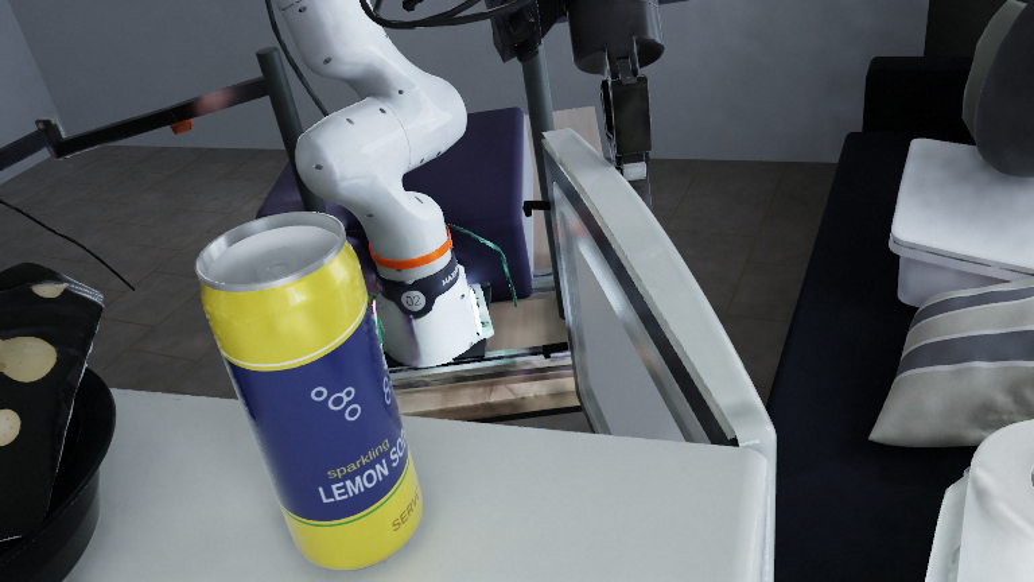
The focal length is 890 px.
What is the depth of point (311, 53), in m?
1.114
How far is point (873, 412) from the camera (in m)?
1.561
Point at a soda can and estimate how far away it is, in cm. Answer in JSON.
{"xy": [276, 311], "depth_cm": 30.5}
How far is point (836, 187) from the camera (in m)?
2.267
